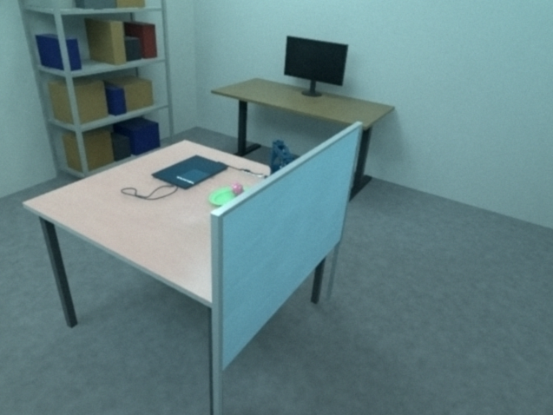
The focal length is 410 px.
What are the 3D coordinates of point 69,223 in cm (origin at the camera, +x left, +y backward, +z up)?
(83.7, -165.0, -6.5)

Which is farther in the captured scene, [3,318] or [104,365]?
[3,318]

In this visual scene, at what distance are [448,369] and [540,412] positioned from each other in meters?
0.416

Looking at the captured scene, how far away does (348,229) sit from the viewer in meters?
3.169

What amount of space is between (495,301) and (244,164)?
5.836 ft

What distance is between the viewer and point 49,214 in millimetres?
1695

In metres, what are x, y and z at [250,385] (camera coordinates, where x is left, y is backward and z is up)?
(0.123, -1.914, -0.835)

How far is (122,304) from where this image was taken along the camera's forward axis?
7.586 ft

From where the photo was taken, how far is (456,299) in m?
2.544

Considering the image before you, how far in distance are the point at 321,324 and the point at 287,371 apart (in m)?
0.378

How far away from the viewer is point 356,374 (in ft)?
6.577

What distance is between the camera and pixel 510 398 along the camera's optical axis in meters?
1.943

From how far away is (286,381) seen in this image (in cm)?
194.4

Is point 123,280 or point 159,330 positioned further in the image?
point 123,280

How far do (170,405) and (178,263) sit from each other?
29.69 inches

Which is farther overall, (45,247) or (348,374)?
(45,247)

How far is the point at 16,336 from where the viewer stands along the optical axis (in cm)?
206.7
